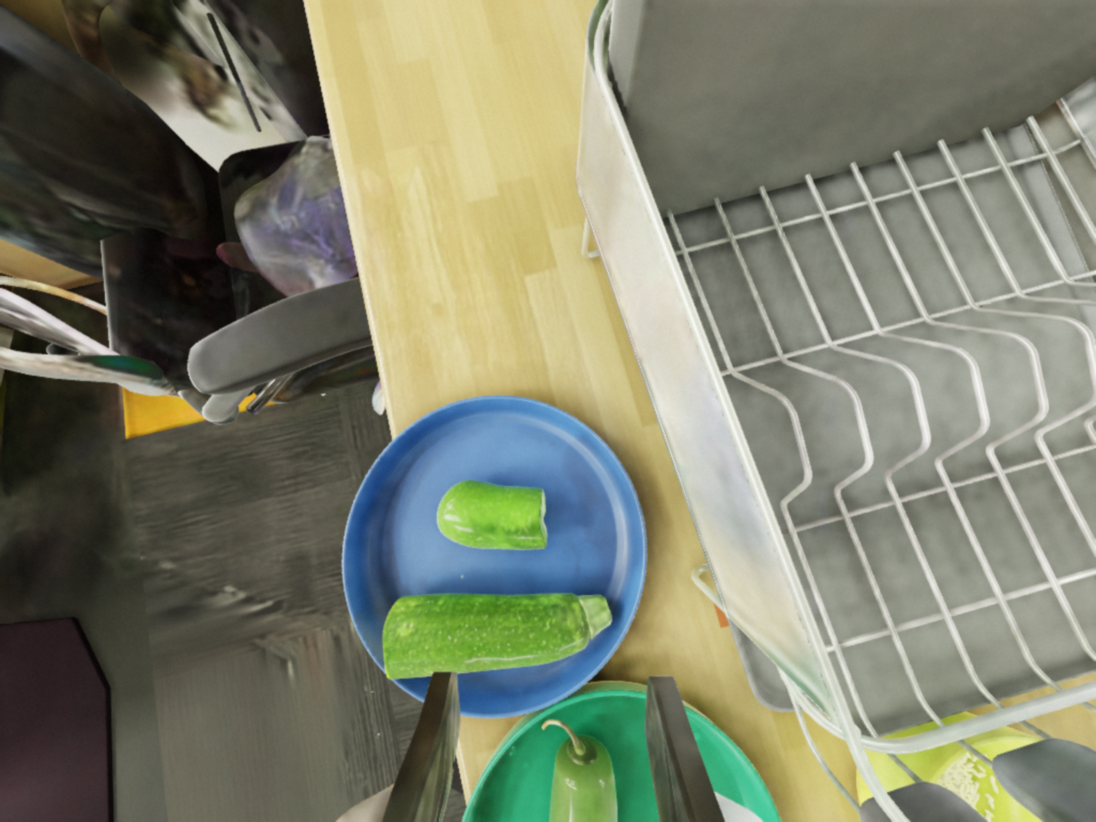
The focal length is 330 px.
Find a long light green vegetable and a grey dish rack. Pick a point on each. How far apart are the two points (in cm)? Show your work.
Long light green vegetable: at (574, 798), depth: about 17.1 cm
Grey dish rack: at (743, 529), depth: about 12.4 cm
Offset in the image plane: about 16.8 cm
Depth offset = 17.1 - 12.4 = 4.7 cm
Total distance = sqrt(offset in the image plane^2 + depth offset^2) = sqrt(16.8^2 + 4.7^2) = 17.4 cm
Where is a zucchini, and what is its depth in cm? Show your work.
Position in the image: (511, 642)
Edge pixels: (382, 638), (610, 621)
Size in the image = sqrt((610 - 382)^2 + (638 - 621)^2) = 229 px
True size: about 12.7 cm
Depth = focal length * true size / size in the image = 330 * 12.7 / 229 = 18.3 cm
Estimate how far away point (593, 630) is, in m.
0.190
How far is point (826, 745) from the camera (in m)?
0.209
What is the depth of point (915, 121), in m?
0.186
